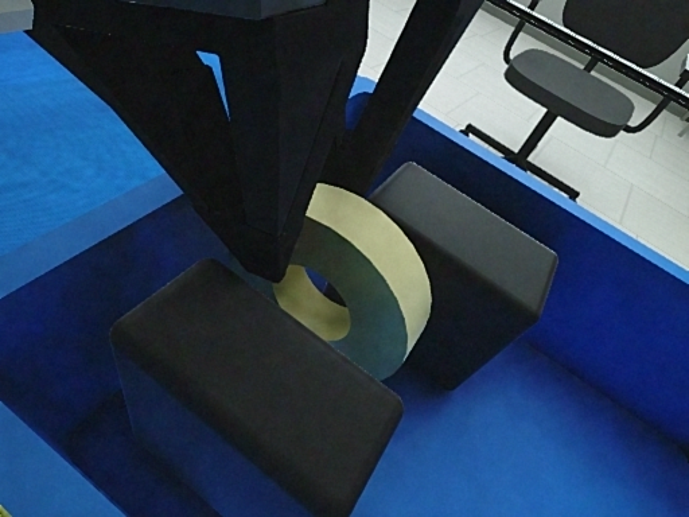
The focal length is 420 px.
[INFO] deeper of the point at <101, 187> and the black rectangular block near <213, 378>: The point at <101, 187>.
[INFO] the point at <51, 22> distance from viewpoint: 2.6 in.
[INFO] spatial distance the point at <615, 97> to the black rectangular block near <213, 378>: 78.5 in.
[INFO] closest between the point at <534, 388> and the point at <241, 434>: The point at <241, 434>.
